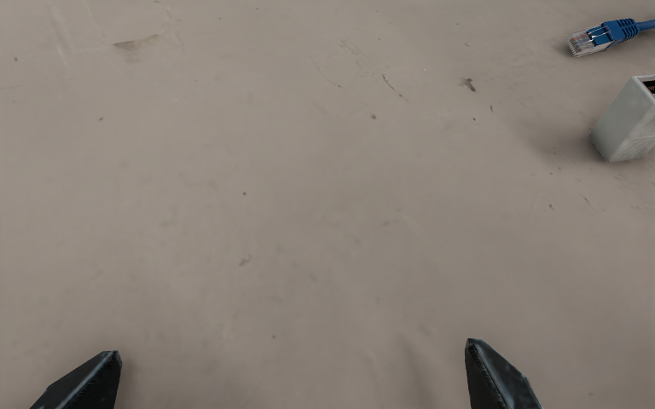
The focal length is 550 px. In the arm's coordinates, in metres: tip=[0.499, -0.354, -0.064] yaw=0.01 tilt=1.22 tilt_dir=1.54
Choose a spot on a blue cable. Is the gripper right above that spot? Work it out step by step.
Blue cable: pixel (628, 26)
Spot straight below the gripper: (284, 391)
Error right in the picture ~ 0.172 m
Error up in the picture ~ 0.193 m
Picture right, in the arm's axes = (cos(yaw), sin(yaw)) = (cos(0.01), sin(0.01)) = (1.000, 0.010)
Picture up, in the arm's axes = (-sin(yaw), cos(yaw)) = (-0.010, 1.000)
Move = error right * picture right + error up * picture up = 0.172 * (1.000, 0.010) + 0.193 * (-0.010, 1.000) = (0.170, 0.195) m
Goal = tip + move = (0.499, -0.354) + (0.170, 0.195) = (0.669, -0.159) m
Distance to move = sqrt(0.170**2 + 0.195**2) = 0.259 m
Lined up (within 0.02 m)? 0.259 >= 0.02, so no
